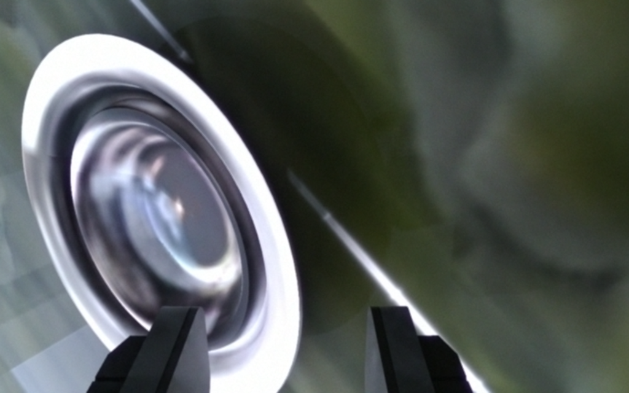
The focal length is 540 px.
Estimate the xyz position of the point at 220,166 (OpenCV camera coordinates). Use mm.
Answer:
(-21, -7, 119)

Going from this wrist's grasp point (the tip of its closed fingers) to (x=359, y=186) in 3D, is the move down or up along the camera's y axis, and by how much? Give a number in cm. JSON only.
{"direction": "up", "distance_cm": 3.3}

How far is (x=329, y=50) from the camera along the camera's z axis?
109 mm

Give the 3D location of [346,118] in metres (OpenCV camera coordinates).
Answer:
(0.007, -0.016, 0.113)

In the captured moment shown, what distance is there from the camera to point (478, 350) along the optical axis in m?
0.11

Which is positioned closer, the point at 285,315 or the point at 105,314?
the point at 285,315

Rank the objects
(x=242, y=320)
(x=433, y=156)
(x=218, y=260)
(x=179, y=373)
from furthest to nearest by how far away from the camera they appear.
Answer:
(x=218, y=260), (x=242, y=320), (x=433, y=156), (x=179, y=373)

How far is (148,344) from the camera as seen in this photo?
0.09 metres

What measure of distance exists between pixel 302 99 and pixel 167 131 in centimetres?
3.1

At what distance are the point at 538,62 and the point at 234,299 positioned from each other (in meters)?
0.09

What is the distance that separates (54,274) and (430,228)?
173mm

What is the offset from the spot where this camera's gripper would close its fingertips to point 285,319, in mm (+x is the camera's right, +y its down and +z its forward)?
(-1, -5, 19)

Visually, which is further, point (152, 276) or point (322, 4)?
point (152, 276)

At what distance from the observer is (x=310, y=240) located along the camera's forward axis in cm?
13.1

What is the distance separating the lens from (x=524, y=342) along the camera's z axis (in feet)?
0.35

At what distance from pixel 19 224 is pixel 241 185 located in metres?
0.16

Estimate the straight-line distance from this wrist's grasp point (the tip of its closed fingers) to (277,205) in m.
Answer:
0.03

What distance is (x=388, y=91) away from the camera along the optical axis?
105 millimetres

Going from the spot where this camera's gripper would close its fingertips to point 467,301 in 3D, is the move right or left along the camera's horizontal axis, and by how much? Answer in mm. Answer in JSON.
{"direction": "right", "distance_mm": 37}

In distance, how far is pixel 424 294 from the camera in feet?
0.38

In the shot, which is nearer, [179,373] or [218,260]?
[179,373]

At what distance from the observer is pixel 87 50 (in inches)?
4.81

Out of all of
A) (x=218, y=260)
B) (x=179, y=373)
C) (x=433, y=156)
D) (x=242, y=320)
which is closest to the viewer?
(x=179, y=373)

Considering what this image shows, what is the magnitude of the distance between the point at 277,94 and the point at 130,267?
3.05 inches

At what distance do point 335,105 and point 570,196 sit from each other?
0.05m

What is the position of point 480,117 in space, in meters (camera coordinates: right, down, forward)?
(0.030, -0.014, 0.096)

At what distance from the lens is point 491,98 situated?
94 millimetres
